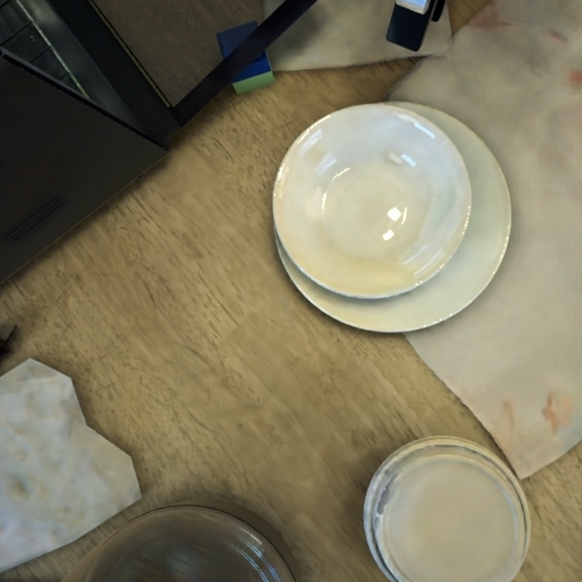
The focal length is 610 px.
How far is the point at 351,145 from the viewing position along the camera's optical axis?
1.483 feet

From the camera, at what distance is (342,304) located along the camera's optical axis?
0.45 metres

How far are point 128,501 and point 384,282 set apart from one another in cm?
25.2

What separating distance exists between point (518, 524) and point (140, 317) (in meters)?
0.31

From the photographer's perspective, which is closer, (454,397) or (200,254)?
(454,397)

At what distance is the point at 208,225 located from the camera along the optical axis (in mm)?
482

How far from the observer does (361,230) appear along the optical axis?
1.486ft

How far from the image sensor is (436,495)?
0.32 m

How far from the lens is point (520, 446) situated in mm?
428

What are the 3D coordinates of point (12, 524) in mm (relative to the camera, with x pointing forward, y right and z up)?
(467, -212, -178)

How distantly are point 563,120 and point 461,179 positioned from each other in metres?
0.11

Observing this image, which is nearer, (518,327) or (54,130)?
(54,130)

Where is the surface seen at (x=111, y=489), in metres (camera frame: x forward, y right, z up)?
(0.461, -0.136, -0.150)

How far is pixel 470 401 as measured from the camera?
437 mm

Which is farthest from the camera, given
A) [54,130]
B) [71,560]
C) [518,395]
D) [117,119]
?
[71,560]

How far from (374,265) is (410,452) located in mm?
154

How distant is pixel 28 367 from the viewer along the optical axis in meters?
0.48
